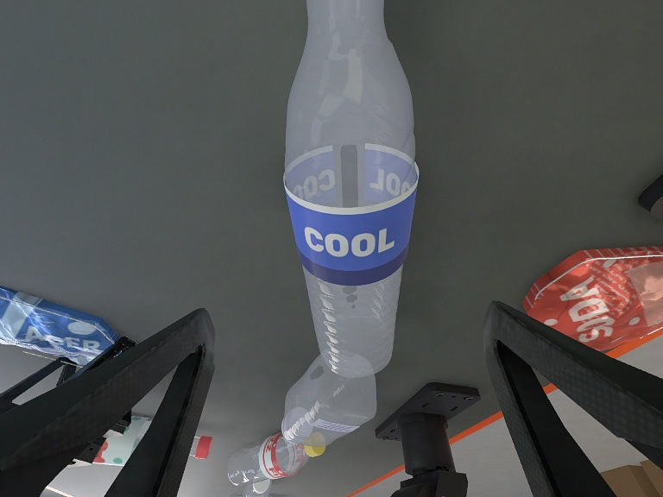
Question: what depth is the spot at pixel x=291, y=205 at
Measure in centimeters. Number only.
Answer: 13

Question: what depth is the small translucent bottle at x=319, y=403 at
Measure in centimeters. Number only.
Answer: 26

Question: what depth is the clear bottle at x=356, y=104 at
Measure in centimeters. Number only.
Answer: 9

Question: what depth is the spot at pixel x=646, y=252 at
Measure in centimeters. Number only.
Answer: 19

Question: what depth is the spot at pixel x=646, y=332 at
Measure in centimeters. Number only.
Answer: 25

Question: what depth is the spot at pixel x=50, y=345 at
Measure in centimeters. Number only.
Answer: 28

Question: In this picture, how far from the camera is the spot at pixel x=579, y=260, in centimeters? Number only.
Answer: 20

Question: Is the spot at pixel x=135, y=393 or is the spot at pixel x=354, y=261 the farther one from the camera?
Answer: spot at pixel x=354, y=261

